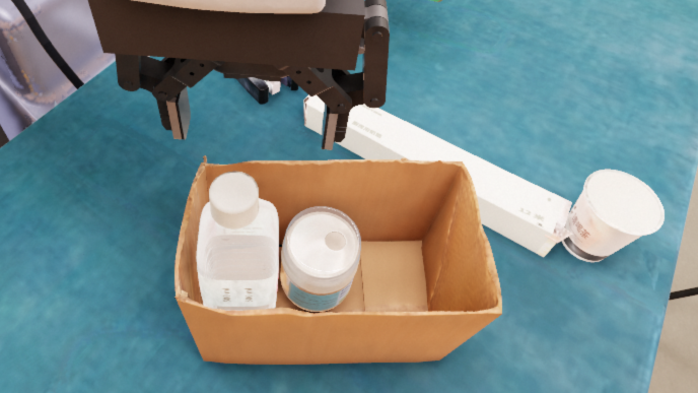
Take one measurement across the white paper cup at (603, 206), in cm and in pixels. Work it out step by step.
Actual size ≈ 7.6 cm
Edges: (587, 176), (624, 246)
Apparent size = sqrt((624 - 587)^2 + (246 - 176)^2) = 79 px
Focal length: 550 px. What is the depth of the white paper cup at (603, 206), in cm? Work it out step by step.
Distance from the camera = focal length * actual size / apparent size = 550 * 7.6 / 79 = 52.9 cm
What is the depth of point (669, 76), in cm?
78.4
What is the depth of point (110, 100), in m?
0.688
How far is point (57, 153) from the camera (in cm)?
63.1
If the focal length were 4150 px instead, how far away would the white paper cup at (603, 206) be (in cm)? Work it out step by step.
Distance from the camera = focal length * actual size / apparent size = 4150 * 7.6 / 79 = 399.2 cm
